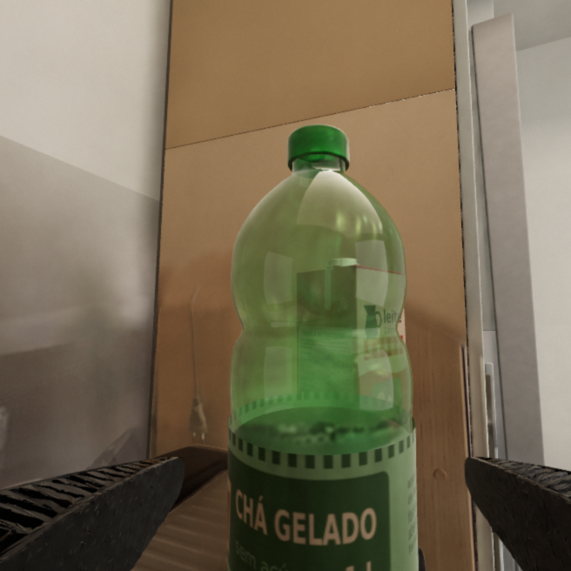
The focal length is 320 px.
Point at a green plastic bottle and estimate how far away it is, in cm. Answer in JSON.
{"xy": [325, 521], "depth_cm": 10.5}
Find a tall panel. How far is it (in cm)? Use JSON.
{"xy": [469, 198], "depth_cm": 35.8}
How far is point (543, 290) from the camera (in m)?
1.476
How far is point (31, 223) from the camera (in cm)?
39.3
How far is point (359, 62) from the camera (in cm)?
41.9
